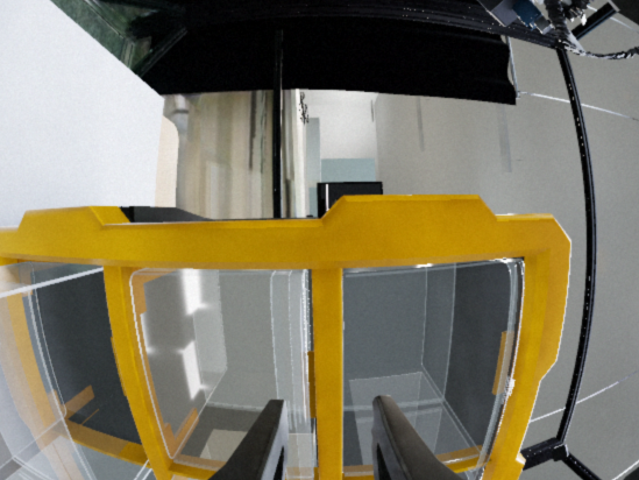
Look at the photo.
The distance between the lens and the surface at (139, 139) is 11.9 in.
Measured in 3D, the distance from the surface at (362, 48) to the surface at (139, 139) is 44.3 in.
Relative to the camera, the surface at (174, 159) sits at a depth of 17.4 in.
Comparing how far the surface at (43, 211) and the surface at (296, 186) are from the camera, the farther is the surface at (296, 186).
